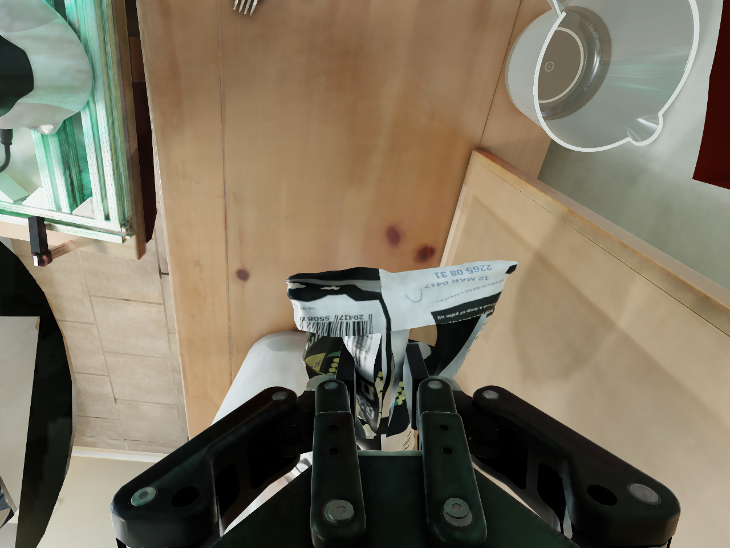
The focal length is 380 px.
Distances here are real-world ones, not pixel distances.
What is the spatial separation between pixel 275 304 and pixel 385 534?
509 mm

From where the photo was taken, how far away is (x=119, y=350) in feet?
5.72

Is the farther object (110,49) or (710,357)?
(110,49)

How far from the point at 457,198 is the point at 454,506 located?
0.45 m

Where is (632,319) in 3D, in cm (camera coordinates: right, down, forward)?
(15.4, 2.6, 21.6)

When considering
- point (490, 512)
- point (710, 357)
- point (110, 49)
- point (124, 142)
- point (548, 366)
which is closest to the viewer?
point (490, 512)

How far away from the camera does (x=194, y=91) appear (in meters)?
0.42

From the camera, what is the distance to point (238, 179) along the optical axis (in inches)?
18.70

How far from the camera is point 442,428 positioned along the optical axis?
0.347 feet

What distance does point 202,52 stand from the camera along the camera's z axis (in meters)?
0.41

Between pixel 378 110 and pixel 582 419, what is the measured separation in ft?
1.20

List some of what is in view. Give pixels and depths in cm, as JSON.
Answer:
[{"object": "clear plastic jug", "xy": [570, 85], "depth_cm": 42.6}]

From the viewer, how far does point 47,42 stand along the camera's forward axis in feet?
1.43

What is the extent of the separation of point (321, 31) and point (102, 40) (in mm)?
309

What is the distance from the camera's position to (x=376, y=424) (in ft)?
0.53

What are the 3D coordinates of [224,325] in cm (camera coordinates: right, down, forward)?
(-21.9, 8.0, 58.6)

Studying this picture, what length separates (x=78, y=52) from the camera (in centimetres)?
47.4

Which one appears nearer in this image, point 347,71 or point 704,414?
point 704,414
